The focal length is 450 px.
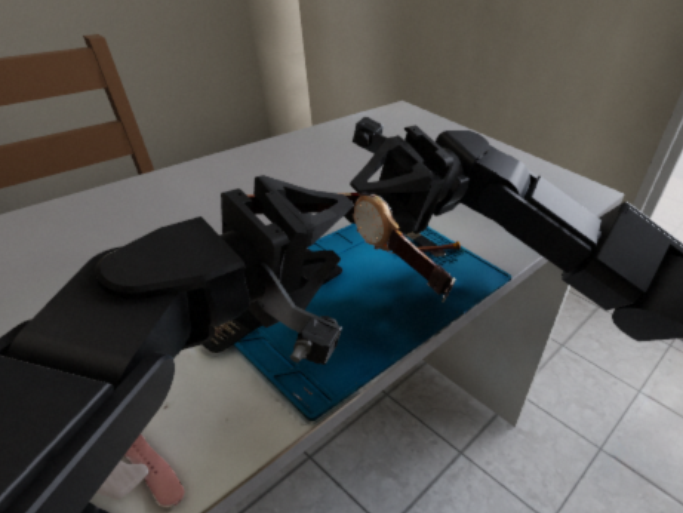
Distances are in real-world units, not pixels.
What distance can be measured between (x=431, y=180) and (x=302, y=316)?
0.209 metres

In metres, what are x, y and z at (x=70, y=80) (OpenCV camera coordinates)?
(-0.556, -0.351, 1.273)

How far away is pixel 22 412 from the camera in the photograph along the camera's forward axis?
9.55 inches

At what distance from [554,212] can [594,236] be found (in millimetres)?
60

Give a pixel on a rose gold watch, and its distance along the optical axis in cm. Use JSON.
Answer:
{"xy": [381, 224], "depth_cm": 44.4}

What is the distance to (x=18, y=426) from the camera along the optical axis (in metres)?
0.236

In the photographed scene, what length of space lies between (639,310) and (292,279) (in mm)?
417

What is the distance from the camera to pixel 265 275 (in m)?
0.368

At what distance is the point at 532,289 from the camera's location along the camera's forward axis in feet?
3.333

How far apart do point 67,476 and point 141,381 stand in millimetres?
63

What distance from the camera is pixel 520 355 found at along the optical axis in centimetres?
112.5

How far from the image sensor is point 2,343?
0.950 feet

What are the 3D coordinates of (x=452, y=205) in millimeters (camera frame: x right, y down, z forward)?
(149, -52, 554)

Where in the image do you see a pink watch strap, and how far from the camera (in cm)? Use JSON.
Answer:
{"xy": [162, 473], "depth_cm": 41.5}

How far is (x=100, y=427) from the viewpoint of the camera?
24.9 cm

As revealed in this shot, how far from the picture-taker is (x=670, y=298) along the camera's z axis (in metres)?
0.466
